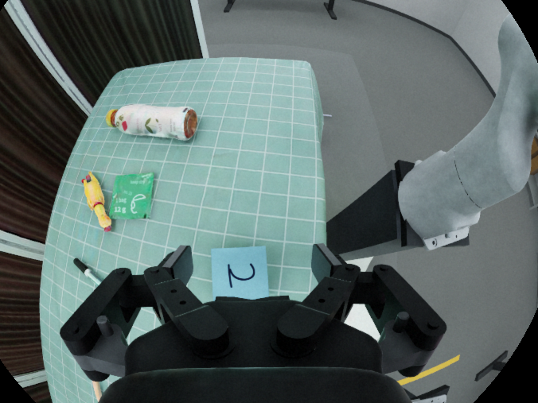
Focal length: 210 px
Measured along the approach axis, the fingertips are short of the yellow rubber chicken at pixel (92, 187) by 18.7 cm.
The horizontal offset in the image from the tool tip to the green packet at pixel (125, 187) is 24.0 cm to the left.
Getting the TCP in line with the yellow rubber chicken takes 30.5 cm to the left and 2.6 cm up.
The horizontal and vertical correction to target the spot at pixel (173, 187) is 14.0 cm to the left and 2.3 cm up.
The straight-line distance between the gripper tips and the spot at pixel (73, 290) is 41.7 cm.
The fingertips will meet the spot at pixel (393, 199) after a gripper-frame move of 27.3 cm to the right, 0.1 cm up and 19.9 cm forward.
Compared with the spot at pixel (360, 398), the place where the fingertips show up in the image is higher.
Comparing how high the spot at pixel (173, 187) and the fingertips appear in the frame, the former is higher.
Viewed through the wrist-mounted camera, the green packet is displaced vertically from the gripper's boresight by 2.4 cm up.
